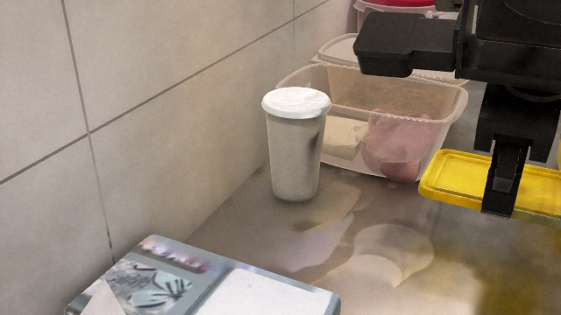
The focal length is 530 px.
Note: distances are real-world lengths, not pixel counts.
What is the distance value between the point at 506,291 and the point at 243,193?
1.104 ft

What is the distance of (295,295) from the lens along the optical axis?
1.533 ft

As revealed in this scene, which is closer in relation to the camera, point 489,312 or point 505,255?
point 489,312

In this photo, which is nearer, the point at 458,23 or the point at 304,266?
the point at 458,23

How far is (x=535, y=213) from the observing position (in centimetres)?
52.6

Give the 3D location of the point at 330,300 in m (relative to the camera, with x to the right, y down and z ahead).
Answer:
(0.044, 0.125, 0.465)

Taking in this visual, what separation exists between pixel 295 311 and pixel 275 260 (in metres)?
0.137

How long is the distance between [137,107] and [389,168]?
369 millimetres

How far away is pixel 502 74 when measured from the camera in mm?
378

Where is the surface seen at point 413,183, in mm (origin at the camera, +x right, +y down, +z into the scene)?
(184, 36, 735)

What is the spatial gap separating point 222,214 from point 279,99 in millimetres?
160

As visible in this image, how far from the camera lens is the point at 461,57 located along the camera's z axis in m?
0.379

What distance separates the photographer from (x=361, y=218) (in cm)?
65.8

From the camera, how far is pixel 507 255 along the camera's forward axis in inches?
23.43

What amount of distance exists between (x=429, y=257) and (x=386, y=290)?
7.8 cm

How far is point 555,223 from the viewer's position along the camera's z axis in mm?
509

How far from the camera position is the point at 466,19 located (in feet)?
1.159

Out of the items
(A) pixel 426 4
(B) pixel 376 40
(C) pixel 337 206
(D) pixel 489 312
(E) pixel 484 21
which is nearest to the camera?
(E) pixel 484 21

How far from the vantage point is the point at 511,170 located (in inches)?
16.25

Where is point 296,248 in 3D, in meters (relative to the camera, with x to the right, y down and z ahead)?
(0.018, 0.104, 0.603)

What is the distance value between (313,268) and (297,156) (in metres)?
0.143

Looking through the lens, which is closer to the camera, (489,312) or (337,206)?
(489,312)

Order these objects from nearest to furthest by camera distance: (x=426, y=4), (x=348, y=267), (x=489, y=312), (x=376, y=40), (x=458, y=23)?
1. (x=458, y=23)
2. (x=376, y=40)
3. (x=489, y=312)
4. (x=348, y=267)
5. (x=426, y=4)
